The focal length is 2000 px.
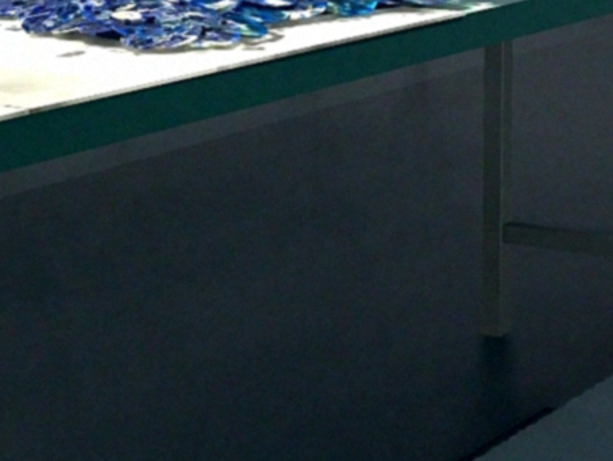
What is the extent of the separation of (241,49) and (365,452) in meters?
1.57

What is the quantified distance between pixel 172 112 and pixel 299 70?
0.438ft

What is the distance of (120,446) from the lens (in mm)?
2807

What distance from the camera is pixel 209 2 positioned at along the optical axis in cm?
134.5

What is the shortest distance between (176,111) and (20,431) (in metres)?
1.78

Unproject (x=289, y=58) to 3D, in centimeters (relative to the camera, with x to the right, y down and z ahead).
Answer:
(-1.1, -10.8, 125.9)

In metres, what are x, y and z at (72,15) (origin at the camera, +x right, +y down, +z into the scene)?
(-0.155, -0.142, 1.325)

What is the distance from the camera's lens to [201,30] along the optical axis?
4.171 feet

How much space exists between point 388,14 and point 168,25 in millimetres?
211

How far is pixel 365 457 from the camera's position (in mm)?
2751

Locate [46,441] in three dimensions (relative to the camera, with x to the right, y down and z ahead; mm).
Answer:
(-365, 296, 2833)

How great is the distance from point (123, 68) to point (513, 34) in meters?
0.42

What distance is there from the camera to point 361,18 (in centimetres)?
140.5

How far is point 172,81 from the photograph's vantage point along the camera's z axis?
1.16 meters

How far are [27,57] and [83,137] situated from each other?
0.16 meters

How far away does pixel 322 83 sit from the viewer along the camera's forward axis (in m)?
1.29

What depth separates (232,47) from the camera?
1.27 metres

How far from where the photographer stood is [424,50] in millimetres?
1400
